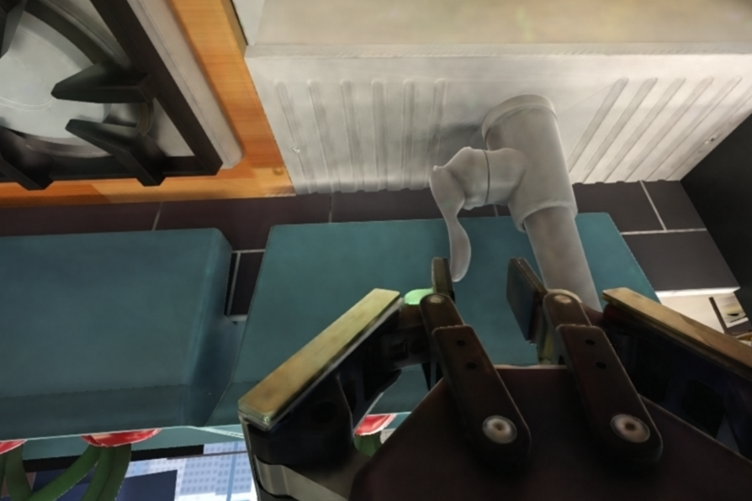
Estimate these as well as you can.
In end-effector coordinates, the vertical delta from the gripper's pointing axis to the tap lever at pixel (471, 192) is three centimetres up.
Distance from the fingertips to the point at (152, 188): twenty-five centimetres.
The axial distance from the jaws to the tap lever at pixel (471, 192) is four centimetres.
